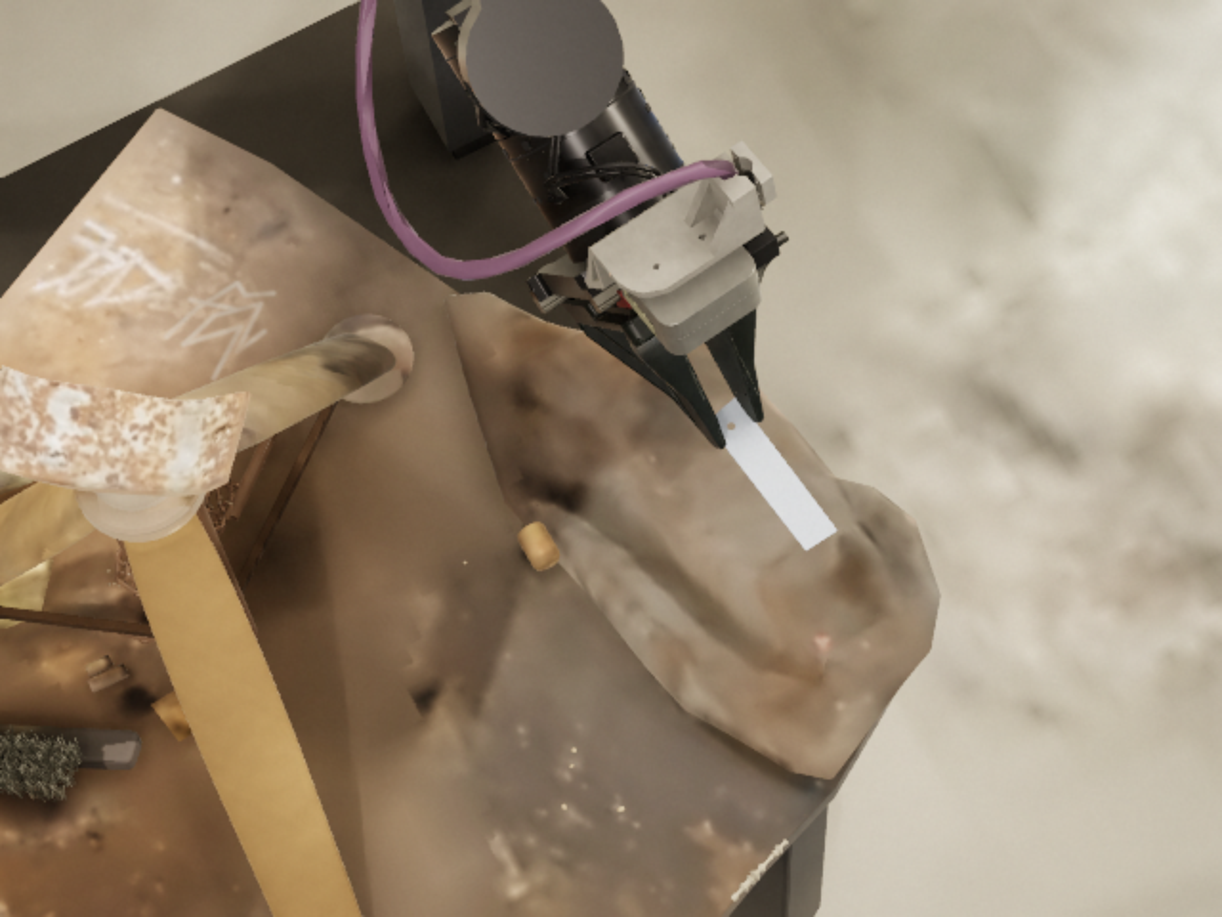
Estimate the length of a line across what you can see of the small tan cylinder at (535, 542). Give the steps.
Actual span ≈ 2.0 cm
Edges: (526, 525), (550, 567)
Span in the image = √((550 - 526)² + (567 - 525)²) = 48 px
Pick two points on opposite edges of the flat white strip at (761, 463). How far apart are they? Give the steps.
Actual span ≈ 7.0 cm
Edges: (720, 409), (821, 540)
Span in the image = √((821 - 720)² + (540 - 409)²) = 165 px
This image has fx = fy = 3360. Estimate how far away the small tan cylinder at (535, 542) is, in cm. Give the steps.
Depth = focal length × actual span / span in the image = 3360 × 2.0 / 48 = 140.0 cm
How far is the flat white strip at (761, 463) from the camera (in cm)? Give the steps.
Depth = focal length × actual span / span in the image = 3360 × 7.0 / 165 = 142.5 cm
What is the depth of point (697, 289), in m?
1.210
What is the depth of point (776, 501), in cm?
136.1
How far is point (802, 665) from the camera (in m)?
1.398
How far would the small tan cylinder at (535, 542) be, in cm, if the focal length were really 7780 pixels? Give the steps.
Depth = focal length × actual span / span in the image = 7780 × 2.0 / 48 = 324.2 cm
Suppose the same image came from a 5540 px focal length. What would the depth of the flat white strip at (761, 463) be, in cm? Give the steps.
Depth = focal length × actual span / span in the image = 5540 × 7.0 / 165 = 235.0 cm
